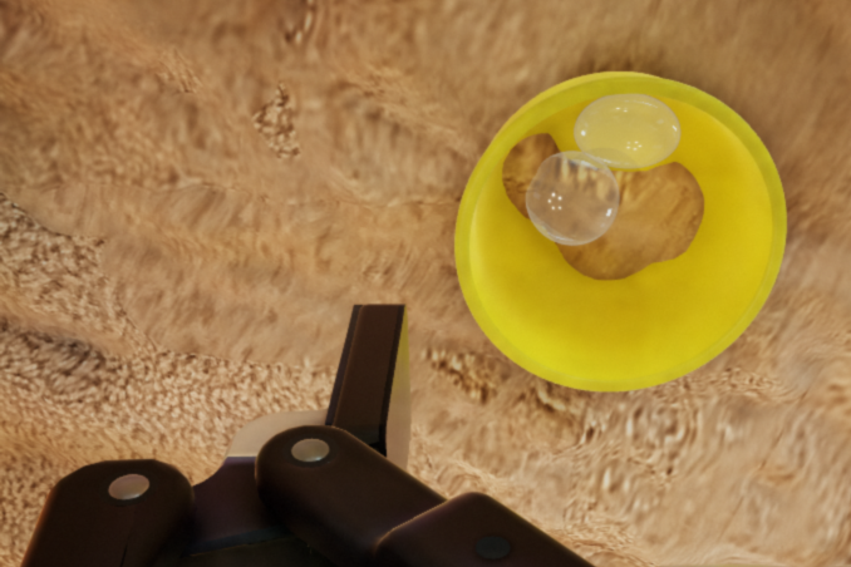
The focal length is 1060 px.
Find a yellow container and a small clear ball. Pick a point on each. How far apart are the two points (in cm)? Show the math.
Yellow container: pixel (658, 331), depth: about 21.5 cm
Small clear ball: pixel (569, 185), depth: about 21.0 cm
Offset in the image plane: about 3.4 cm
Depth offset = 21.5 - 21.0 = 0.5 cm
Distance = sqrt(offset in the image plane^2 + depth offset^2) = sqrt(3.4^2 + 0.5^2) = 3.4 cm
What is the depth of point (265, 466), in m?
0.11
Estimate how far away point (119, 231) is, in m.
0.22
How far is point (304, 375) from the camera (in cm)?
23.5
